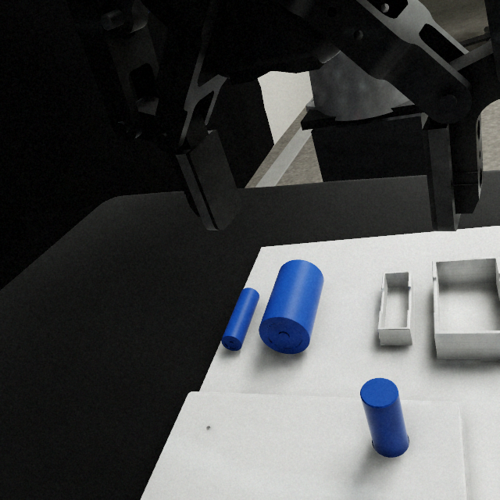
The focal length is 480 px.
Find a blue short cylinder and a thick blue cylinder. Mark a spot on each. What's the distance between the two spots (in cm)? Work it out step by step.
Blue short cylinder: pixel (392, 444), depth ≈ 21.1 cm
Thick blue cylinder: pixel (276, 326), depth ≈ 29.4 cm
Offset across the image ≈ 6.1 cm
Depth offset = 29.4 − 21.1 = 8.3 cm
Straight-line distance = √(offset across the image² + depth offset²) = √(6.1² + 8.3²) = 10.3 cm
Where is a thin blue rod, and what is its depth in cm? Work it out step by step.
Location: (229, 337)
Edges: (231, 315), (250, 323)
Span in the image = √((250 − 231)² + (323 − 315)²) = 21 px
Physical span ≈ 1.5 cm
Distance from the camera = focal length × physical span ÷ span in the image = 480 × 1.5 ÷ 21 = 34.3 cm
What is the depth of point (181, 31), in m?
0.145
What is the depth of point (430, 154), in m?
0.140
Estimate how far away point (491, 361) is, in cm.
25.7
